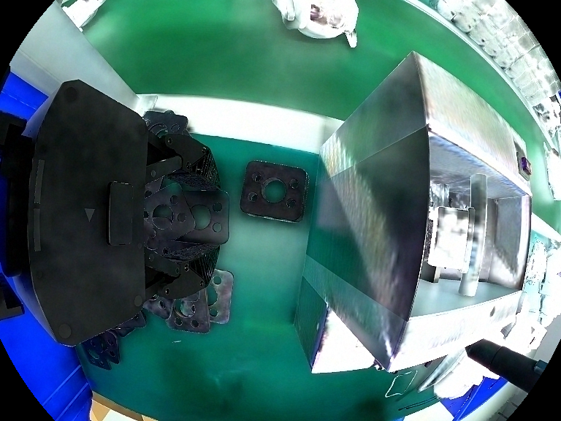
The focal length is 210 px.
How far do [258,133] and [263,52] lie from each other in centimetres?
11.9

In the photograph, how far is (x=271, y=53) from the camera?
0.705 ft

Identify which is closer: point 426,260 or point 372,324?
point 372,324

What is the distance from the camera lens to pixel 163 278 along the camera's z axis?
106mm

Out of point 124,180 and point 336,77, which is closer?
point 124,180

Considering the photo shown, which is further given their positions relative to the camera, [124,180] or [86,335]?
[124,180]

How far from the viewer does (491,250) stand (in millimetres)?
107

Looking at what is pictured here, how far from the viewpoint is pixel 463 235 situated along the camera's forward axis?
0.082m

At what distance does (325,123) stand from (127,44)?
324 mm

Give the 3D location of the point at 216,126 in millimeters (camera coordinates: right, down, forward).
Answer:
(-66, -87, 202)

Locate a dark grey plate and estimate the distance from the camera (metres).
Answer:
[193, 198], 0.193 metres

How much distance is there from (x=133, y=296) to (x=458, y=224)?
153mm

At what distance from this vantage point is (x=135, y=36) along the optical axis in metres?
0.193

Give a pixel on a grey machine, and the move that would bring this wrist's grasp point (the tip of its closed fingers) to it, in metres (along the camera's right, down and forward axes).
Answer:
(416, 140), offset (0.113, -0.033, -0.135)

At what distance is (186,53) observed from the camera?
203mm

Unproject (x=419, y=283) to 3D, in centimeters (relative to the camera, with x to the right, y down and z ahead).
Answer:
(8.8, 4.6, 10.8)

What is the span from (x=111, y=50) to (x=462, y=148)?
1.398 feet

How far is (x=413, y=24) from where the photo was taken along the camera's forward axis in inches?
10.04

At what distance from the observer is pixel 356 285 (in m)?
0.098
